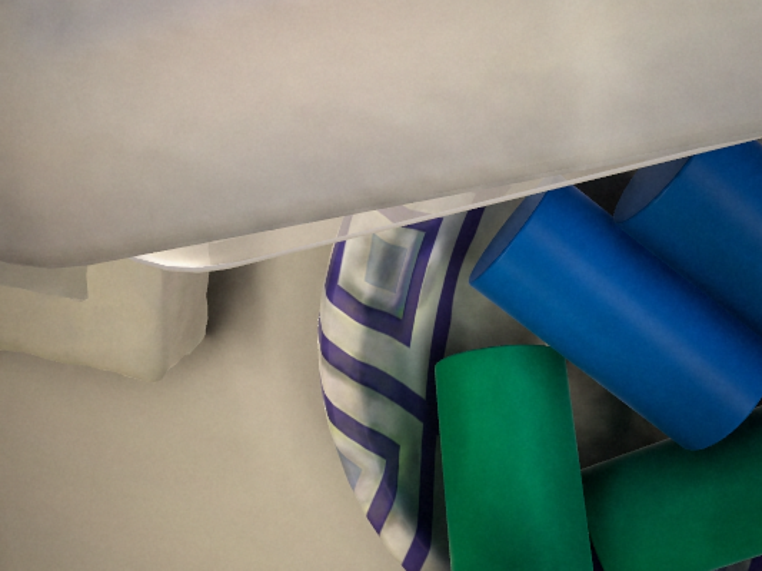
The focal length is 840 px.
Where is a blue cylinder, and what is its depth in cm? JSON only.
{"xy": [641, 338], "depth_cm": 16.4}
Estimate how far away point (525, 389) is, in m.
0.173
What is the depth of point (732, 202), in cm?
15.3
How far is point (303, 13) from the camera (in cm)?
6.6
